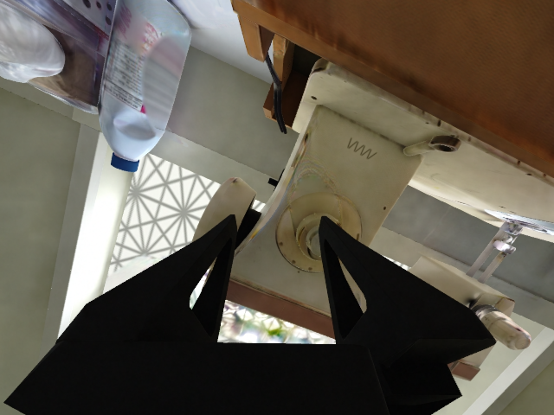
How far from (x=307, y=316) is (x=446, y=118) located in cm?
18.8

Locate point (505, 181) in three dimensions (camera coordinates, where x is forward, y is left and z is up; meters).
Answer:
(0.130, -0.166, 0.019)

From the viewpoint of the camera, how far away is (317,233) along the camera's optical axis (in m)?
0.140

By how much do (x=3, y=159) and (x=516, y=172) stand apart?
78.7cm

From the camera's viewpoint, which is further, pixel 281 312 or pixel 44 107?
pixel 44 107

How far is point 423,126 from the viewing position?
0.354ft

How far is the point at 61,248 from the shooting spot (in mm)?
421

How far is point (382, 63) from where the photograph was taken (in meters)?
0.084

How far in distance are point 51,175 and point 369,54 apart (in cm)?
61.2

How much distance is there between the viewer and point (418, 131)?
0.381ft

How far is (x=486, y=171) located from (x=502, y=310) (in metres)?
0.187

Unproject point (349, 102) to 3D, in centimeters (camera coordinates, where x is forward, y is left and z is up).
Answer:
(11.9, -4.8, 7.0)

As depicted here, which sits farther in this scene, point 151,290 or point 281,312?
point 281,312

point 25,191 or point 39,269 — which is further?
point 39,269

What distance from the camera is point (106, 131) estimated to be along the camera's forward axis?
0.257 m

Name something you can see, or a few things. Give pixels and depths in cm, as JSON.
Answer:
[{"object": "white bottle", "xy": [144, 67], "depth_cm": 23.5}, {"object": "off-white ring-ended rod", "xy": [441, 141], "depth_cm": 10.7}, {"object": "black power cord", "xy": [278, 103], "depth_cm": 18.3}]

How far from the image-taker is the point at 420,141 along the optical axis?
128 mm

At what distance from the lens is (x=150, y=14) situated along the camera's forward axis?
221 mm
